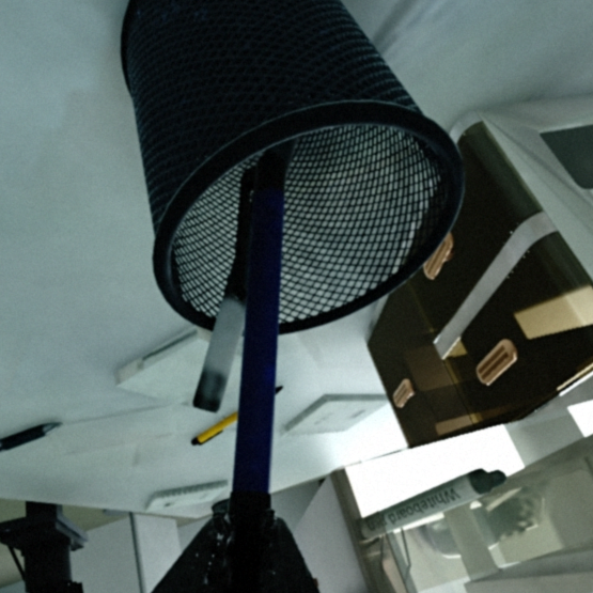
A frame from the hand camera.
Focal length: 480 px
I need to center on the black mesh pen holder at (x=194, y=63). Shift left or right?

left

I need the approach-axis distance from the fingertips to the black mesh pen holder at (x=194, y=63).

6.2 cm

